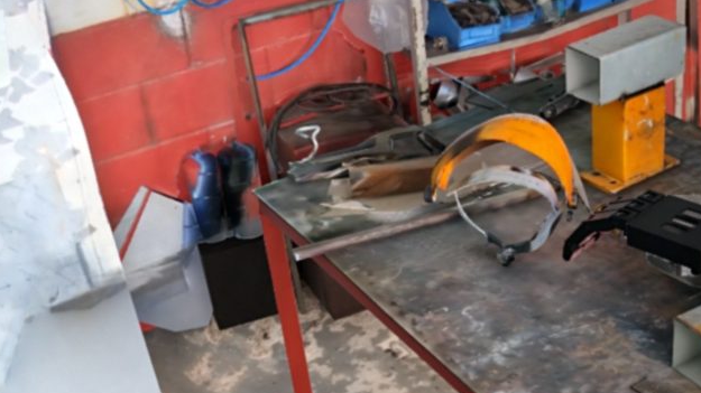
What is the longest measurement of the grey rectangular tube at <640, 65>? -> Roughly 0.2m.
depth of the yellow face shield at <534, 149> -> I'd estimate 2.0m.
Would a 0.18m slot accommodate the grey rectangular tube at <640, 65> widthwise? -> yes
